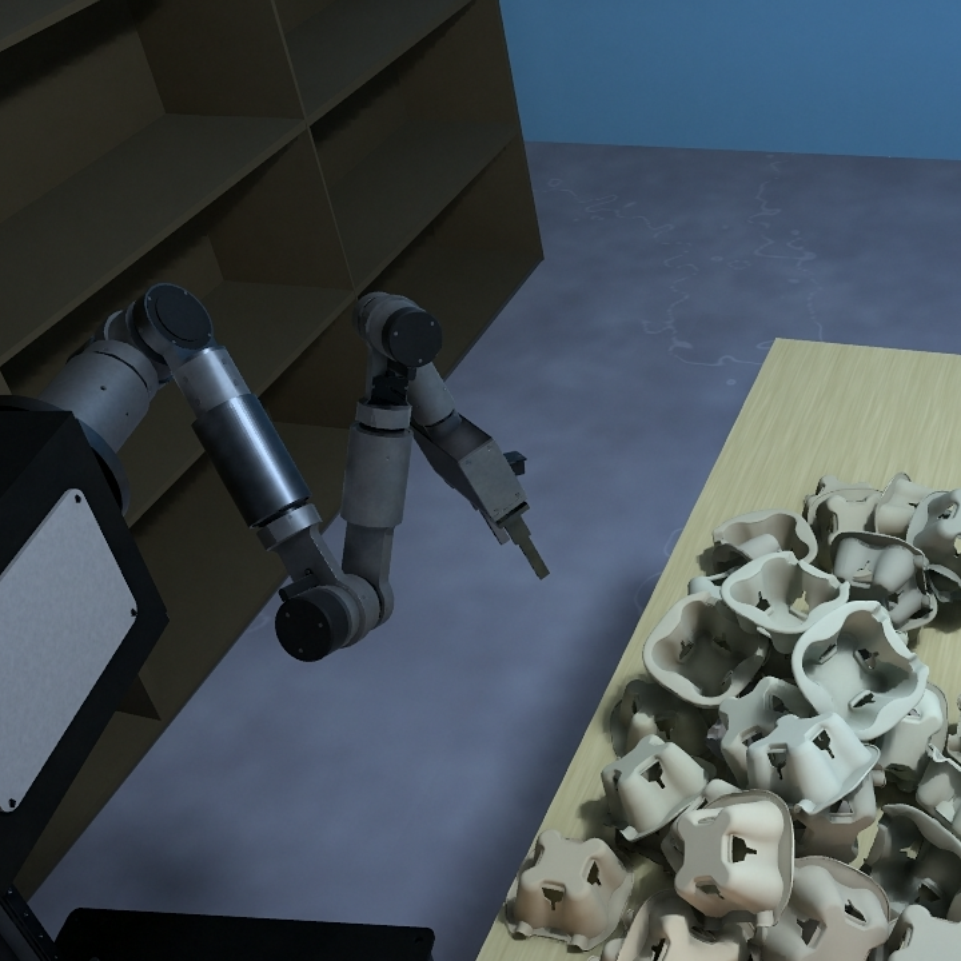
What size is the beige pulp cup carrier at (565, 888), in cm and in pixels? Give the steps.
Physical size ≈ 10.9 cm
Edges: (515, 876), (627, 903)
Size in the image = √((627 - 515)² + (903 - 876)²) = 115 px
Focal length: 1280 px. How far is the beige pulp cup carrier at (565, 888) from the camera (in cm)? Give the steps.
Distance from the camera = focal length · physical size / size in the image = 1280 · 10.9 / 115 = 121.3 cm
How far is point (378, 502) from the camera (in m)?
1.217
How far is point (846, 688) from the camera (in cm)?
113.4
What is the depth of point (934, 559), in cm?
131.8
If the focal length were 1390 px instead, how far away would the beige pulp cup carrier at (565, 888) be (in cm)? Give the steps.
Distance from the camera = focal length · physical size / size in the image = 1390 · 10.9 / 115 = 131.7 cm
